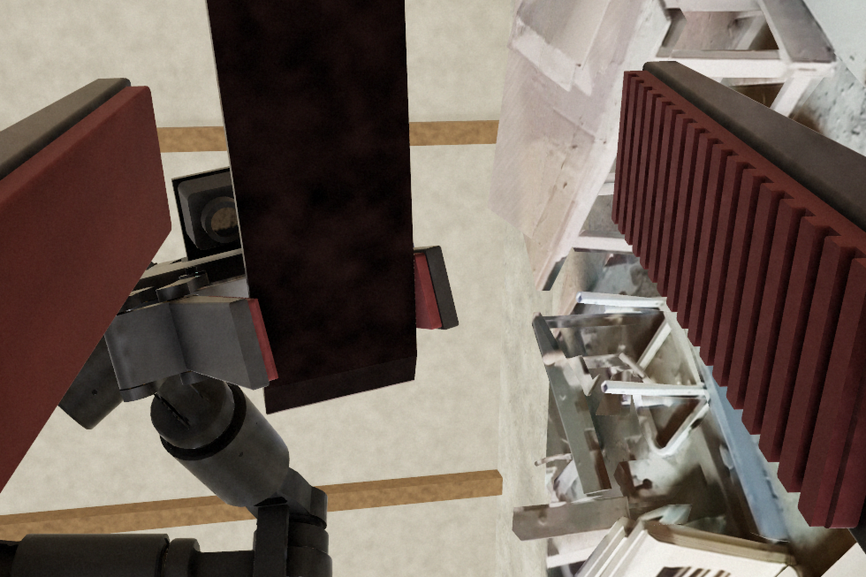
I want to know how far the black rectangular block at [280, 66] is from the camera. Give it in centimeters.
20 cm.
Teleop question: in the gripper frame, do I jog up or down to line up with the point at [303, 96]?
Down.
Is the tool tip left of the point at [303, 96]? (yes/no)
No.
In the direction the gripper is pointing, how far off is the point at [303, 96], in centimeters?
8 cm.
